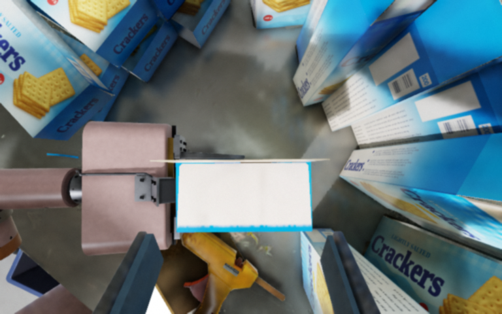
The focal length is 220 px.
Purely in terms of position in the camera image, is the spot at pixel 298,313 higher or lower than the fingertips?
lower
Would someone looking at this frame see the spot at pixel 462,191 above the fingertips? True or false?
true
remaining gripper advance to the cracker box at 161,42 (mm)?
378 mm
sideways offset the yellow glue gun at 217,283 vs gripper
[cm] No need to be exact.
left 5 cm
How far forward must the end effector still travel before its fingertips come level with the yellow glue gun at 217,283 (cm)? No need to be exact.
13 cm
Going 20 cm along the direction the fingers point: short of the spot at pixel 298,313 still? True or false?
false
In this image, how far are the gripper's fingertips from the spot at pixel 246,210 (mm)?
74 mm
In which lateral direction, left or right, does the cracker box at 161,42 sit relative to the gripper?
left
